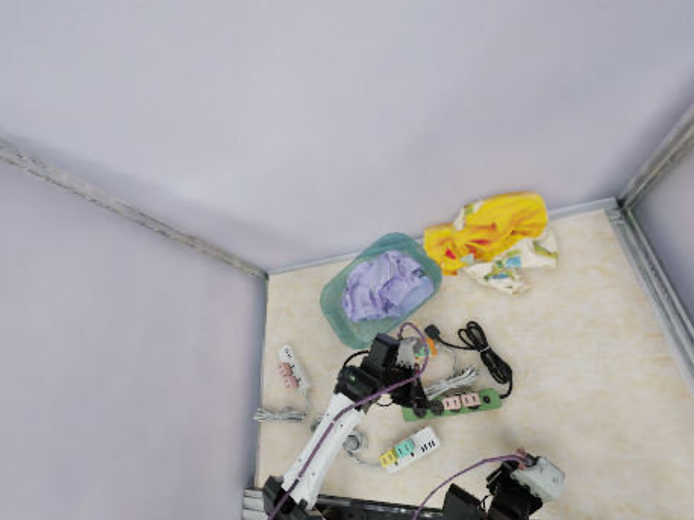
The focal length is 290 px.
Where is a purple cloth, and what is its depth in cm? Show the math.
Pixel: (399, 294)
Edge pixels: (349, 319), (416, 260)
Apparent size = √((416 − 349)² + (319 − 260)²) = 89 px
Actual size ≈ 28.3 cm
Distance from the camera = focal length × actual size ÷ apparent size = 290 × 28.3 ÷ 89 = 92.2 cm
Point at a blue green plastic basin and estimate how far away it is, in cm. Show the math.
Pixel: (367, 329)
Edge pixels: (332, 328), (425, 251)
Apparent size = √((425 − 332)² + (328 − 251)²) = 121 px
Actual size ≈ 37.4 cm
Distance from the camera = focal length × actual size ÷ apparent size = 290 × 37.4 ÷ 121 = 89.6 cm
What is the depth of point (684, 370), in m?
0.64
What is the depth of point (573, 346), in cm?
72.2
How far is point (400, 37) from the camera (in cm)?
42.2
